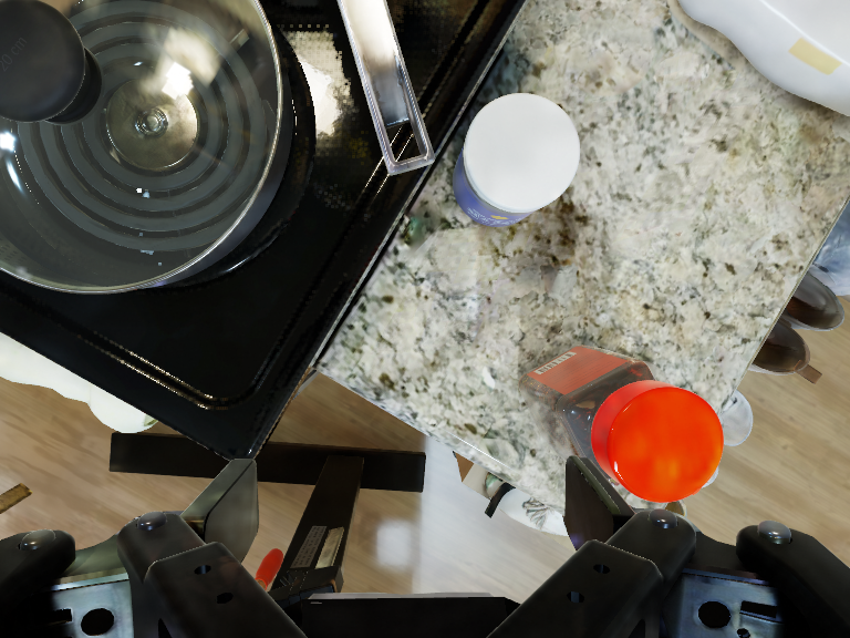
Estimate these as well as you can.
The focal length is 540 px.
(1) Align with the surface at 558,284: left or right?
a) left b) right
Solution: b) right
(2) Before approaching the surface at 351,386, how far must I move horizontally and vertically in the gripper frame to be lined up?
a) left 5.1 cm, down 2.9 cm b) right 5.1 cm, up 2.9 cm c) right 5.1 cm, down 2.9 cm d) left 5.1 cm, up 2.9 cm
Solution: a) left 5.1 cm, down 2.9 cm
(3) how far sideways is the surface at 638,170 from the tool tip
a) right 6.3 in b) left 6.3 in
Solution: a) right 6.3 in
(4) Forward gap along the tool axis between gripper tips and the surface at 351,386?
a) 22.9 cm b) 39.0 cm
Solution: a) 22.9 cm
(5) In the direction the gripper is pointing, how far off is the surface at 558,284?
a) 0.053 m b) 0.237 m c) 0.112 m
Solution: b) 0.237 m
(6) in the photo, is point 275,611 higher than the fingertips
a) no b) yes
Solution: a) no
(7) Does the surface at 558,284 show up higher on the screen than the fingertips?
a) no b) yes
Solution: b) yes
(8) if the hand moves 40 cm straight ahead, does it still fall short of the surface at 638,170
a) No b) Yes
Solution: a) No
